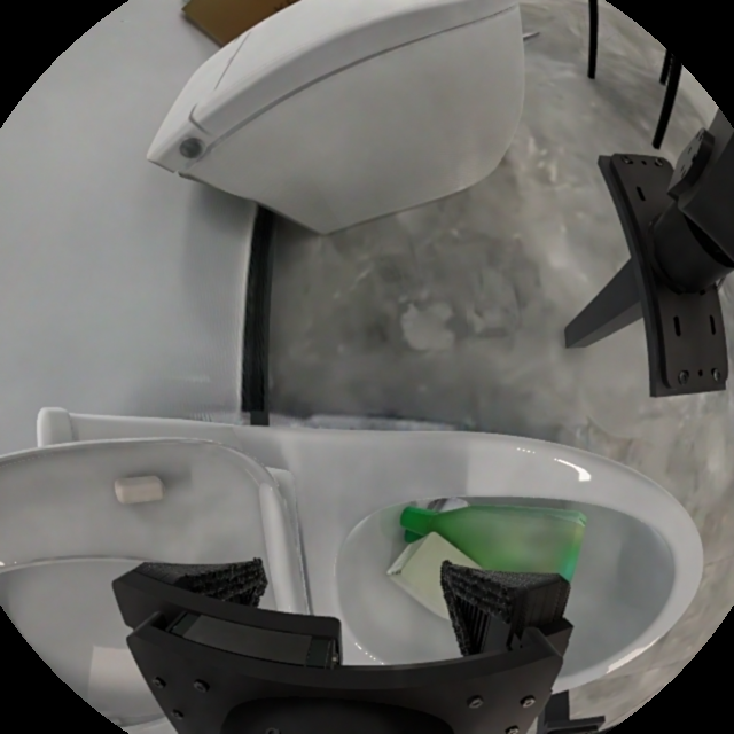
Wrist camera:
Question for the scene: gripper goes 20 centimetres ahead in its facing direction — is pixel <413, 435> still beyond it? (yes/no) No.
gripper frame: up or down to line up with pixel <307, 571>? The gripper should go down.
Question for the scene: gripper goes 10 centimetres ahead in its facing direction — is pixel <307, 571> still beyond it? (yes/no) Yes.
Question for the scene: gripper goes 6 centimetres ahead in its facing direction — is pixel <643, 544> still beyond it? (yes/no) Yes.
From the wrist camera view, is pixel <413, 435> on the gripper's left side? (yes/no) No.
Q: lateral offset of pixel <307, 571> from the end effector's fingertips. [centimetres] About 5.9 centimetres left, I think.
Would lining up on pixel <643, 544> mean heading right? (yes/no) Yes.
